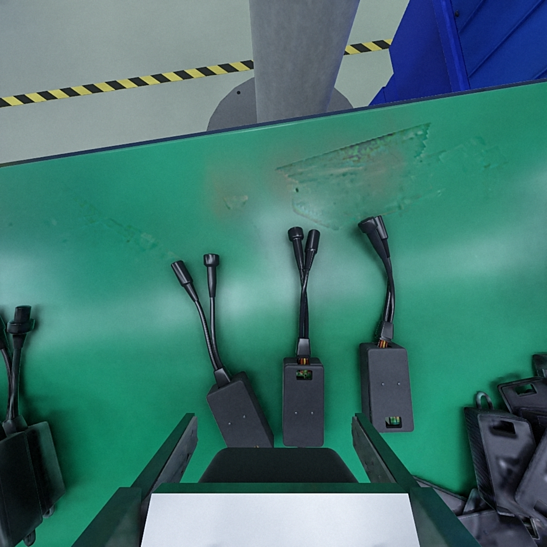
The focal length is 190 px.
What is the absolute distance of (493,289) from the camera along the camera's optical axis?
0.181 m

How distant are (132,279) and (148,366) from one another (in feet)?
0.278

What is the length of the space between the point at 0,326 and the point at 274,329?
0.251 metres

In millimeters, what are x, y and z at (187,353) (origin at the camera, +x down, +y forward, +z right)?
(76, 176, -82)

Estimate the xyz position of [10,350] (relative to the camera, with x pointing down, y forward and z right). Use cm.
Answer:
(7.3, 17.6, -24.8)

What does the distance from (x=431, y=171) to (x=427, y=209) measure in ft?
0.127

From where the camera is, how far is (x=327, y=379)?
0.176m

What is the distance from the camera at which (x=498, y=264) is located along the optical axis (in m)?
0.183

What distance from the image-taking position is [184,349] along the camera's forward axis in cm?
17.7

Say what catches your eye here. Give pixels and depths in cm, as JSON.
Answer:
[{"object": "black housing cover", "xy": [311, 398], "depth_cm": 15.8}, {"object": "electronic component", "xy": [297, 239], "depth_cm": 16.8}]

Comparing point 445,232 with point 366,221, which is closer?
point 366,221

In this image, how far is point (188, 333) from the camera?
17.7cm

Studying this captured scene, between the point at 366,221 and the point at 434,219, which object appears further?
the point at 434,219

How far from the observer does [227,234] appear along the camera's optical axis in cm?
18.2

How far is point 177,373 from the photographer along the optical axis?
176 millimetres

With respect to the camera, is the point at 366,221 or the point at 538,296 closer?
the point at 366,221

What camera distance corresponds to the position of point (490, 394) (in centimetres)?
17.7

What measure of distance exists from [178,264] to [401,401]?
227 mm
